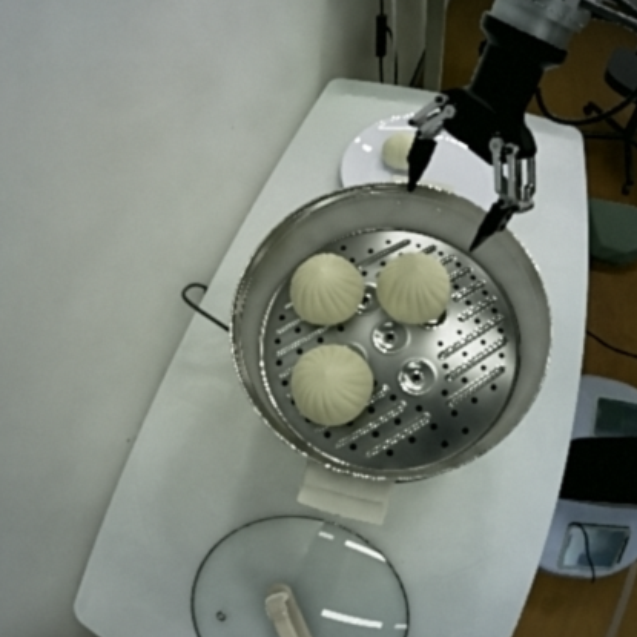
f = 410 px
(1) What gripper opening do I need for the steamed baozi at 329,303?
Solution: ~3.0 in
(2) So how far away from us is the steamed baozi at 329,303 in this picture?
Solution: ~15.8 in
